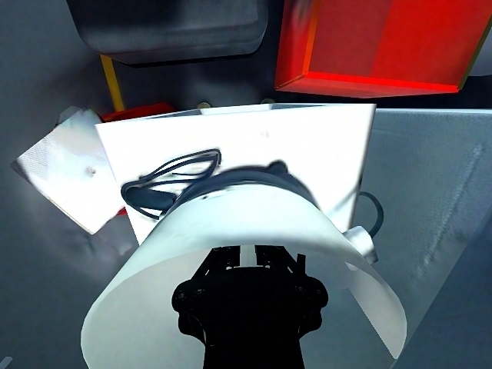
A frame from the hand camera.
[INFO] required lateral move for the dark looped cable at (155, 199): left
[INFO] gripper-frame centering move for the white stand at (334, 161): right by 12.3 centimetres and up by 3.3 centimetres
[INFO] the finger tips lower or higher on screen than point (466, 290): higher
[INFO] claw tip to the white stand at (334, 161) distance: 16.5 centimetres
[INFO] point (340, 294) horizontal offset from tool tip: right by 12.0 centimetres
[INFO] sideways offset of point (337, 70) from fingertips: right by 8.4 centimetres
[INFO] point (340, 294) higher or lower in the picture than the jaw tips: lower
